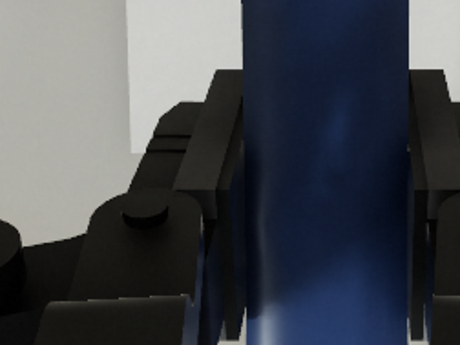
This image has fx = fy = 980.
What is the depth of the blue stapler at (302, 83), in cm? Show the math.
Real size: about 2.1 cm
Edge pixels: (242, 83), (408, 83)
Size in pixels = 408 - 242 = 166 px
Depth = focal length * real size / size in pixels = 980 * 2.1 / 166 = 12.4 cm
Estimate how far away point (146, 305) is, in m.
0.08
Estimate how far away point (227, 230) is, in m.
0.12
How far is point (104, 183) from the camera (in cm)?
23.5
